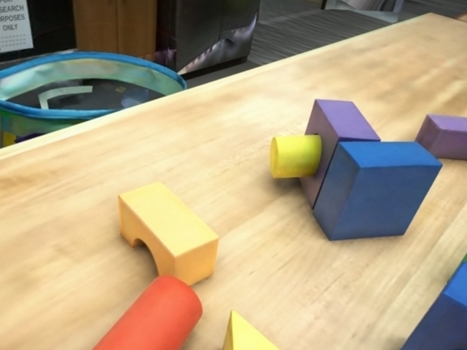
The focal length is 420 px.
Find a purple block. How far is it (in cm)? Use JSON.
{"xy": [456, 142], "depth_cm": 48.3}
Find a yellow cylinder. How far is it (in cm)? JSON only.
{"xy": [300, 164], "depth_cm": 37.6}
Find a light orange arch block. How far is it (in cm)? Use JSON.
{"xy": [185, 239], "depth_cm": 27.9}
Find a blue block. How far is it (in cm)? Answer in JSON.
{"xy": [395, 192], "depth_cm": 33.5}
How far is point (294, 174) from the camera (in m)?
0.385
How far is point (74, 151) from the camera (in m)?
0.417
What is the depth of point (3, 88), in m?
0.682
